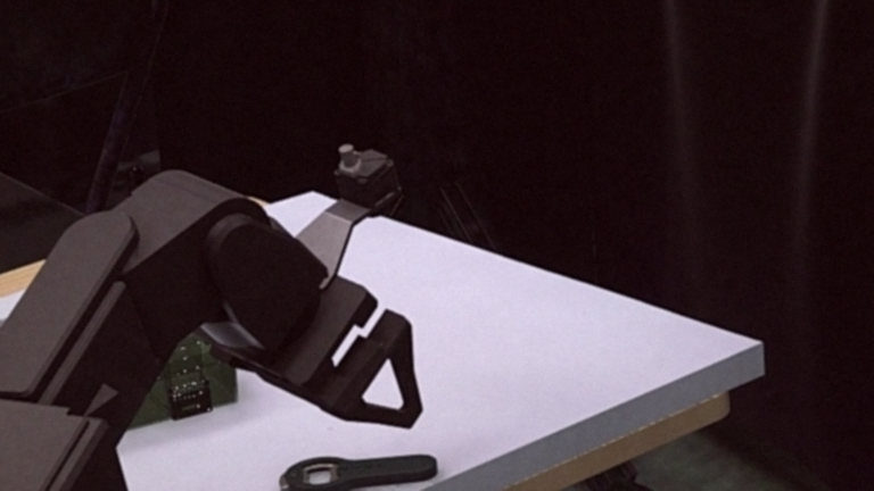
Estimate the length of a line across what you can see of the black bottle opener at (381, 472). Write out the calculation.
Actual size ≈ 9.7 cm
Edge pixels: (281, 475), (438, 471)
Size in pixels = √((438 − 281)² + (475 − 471)²) = 157 px
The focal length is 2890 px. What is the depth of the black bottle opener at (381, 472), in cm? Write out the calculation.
Distance = focal length × actual size ÷ size in pixels = 2890 × 9.7 ÷ 157 = 178.6 cm
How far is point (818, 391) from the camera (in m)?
2.970
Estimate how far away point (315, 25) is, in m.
3.296
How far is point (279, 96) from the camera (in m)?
3.300
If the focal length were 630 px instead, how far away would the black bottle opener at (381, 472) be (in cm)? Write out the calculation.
Distance = focal length × actual size ÷ size in pixels = 630 × 9.7 ÷ 157 = 38.9 cm
